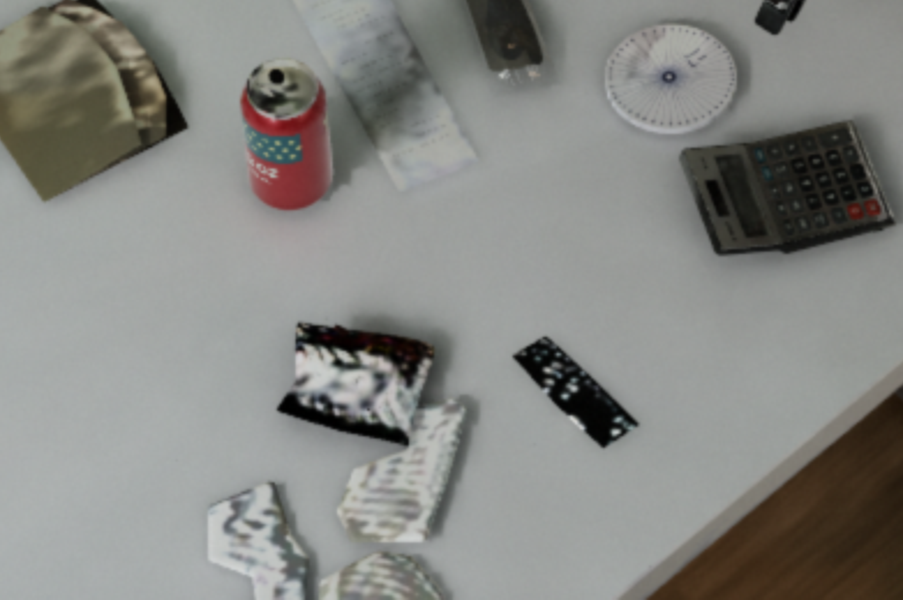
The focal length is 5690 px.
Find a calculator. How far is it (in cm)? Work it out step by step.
Location: (765, 183)
Endpoints: (697, 207), (877, 176)
Size in the image = √((877 − 697)² + (207 − 176)²) = 183 px
Actual size ≈ 14.5 cm
Depth = focal length × actual size / size in the image = 5690 × 14.5 / 183 = 450.8 cm
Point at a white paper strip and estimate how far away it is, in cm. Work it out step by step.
Location: (391, 114)
Endpoints: (338, 83), (412, 42)
Size in the image = √((412 − 338)² + (83 − 42)²) = 85 px
Actual size ≈ 6.9 cm
Depth = focal length × actual size / size in the image = 5690 × 6.9 / 85 = 461.9 cm
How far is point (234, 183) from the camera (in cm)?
441.6
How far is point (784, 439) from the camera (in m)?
4.26
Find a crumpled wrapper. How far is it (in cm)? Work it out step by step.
Location: (347, 363)
Endpoints: (295, 366), (420, 394)
Size in the image = √((420 − 295)² + (394 − 366)²) = 128 px
Actual size ≈ 9.6 cm
Depth = focal length × actual size / size in the image = 5690 × 9.6 / 128 = 426.8 cm
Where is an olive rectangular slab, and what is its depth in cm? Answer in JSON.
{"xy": [61, 56], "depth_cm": 447.6}
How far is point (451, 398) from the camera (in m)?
4.29
